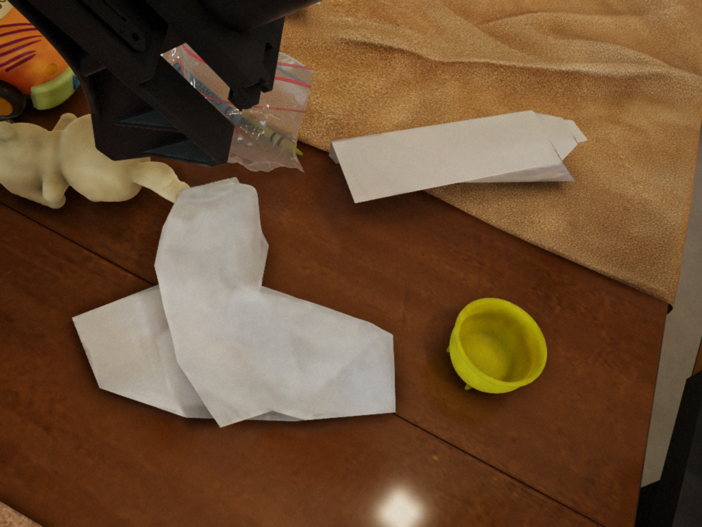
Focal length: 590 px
Between the yellow cup near (516, 355) and the white crumpled paper near (241, 337), what's the distance? Tell me briefly. Approximately 17.9 centimeters.
I'd like the distance from the camera to the spot at (428, 340). Tell me briefly. 39.6 centimeters, roughly.
Looking at this photo, what's the depth of the long white box near (474, 150)? Tell me briefly. 44.0 centimeters.
Estimate the distance from the camera to the yellow cup near (516, 355). Tell me briefly. 39.2 centimeters from the camera.
